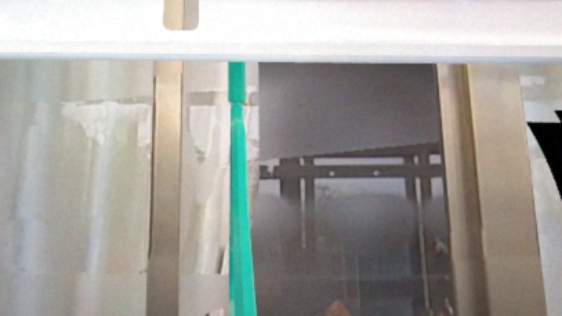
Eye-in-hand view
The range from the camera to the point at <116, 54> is 22 centimetres.
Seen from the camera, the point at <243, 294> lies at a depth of 14 centimetres.
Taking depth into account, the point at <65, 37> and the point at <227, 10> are 7 centimetres apart.
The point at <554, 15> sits 25 centimetres from the camera.
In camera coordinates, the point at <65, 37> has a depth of 22 centimetres.
